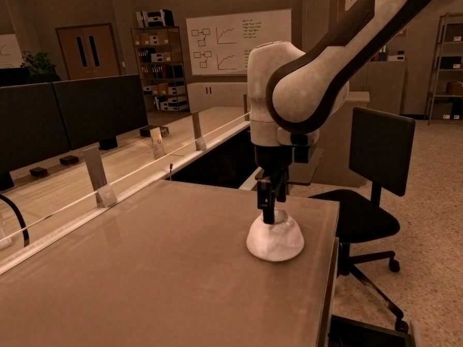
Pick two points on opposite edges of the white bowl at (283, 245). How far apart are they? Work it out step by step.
Real size ≈ 11.2 cm
Edge pixels: (256, 256), (293, 219)
Size in the image = √((293 − 256)² + (256 − 219)²) = 52 px
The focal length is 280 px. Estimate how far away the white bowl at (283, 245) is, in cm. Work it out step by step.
Distance from the camera = focal length × real size ÷ size in the image = 280 × 11.2 ÷ 52 = 60.3 cm
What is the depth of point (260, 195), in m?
0.514
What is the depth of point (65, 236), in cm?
67.6
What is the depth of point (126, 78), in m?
1.723
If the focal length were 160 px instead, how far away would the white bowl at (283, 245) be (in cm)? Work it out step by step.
Distance from the camera = focal length × real size ÷ size in the image = 160 × 11.2 ÷ 52 = 34.5 cm
